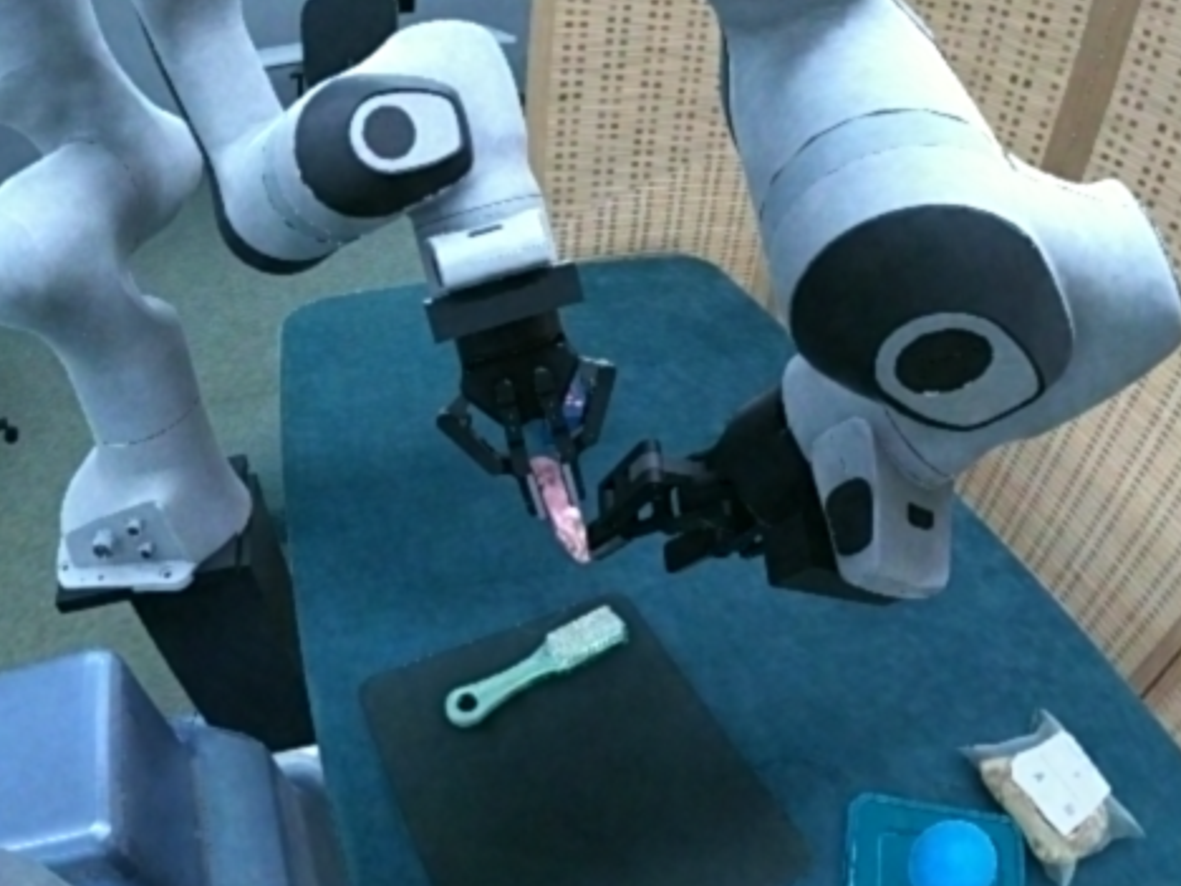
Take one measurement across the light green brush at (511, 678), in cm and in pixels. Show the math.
Real size ~ 16.0 cm
Opposite edges: (446, 713), (622, 621)
Size in the image = sqrt((622 - 446)**2 + (713 - 621)**2) = 199 px
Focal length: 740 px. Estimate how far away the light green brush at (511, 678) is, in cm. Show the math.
Distance from the camera = focal length * real size / size in the image = 740 * 16.0 / 199 = 59.5 cm
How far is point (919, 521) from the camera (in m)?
0.315
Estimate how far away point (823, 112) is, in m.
0.211
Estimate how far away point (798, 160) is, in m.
0.215
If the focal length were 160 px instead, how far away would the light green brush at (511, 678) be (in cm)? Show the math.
Distance from the camera = focal length * real size / size in the image = 160 * 16.0 / 199 = 12.9 cm
